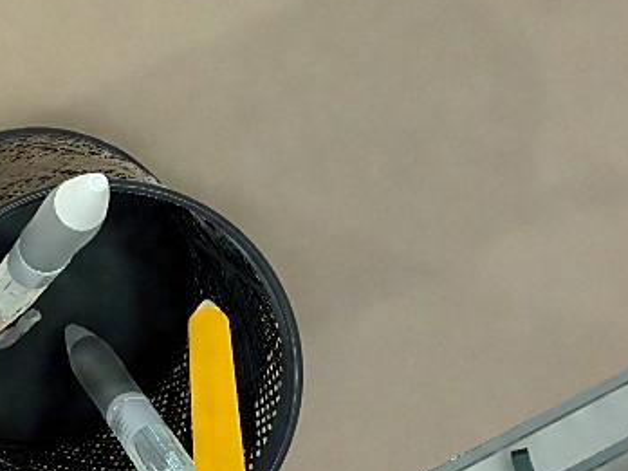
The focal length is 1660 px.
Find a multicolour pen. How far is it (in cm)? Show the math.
Position in the image: (26, 258)
Edge pixels: (18, 241), (61, 271)
Span in pixels = sqrt((61 - 18)^2 + (271 - 241)^2) = 52 px
True span: about 1.1 cm
Depth = focal length * true span / span in pixels = 1660 * 1.1 / 52 = 35.1 cm
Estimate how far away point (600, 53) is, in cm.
44.1
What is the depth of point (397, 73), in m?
0.429
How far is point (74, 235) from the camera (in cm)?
29.3
